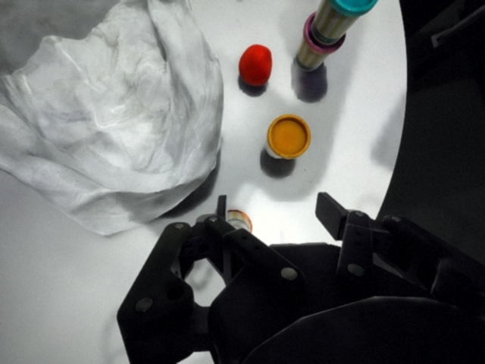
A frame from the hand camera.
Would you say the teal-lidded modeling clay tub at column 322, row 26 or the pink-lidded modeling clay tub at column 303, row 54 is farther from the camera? The pink-lidded modeling clay tub.
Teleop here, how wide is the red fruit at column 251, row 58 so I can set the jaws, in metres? 0.04 metres.
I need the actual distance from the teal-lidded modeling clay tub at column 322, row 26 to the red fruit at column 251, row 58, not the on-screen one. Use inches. 3 inches.
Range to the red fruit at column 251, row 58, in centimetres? 25 centimetres.
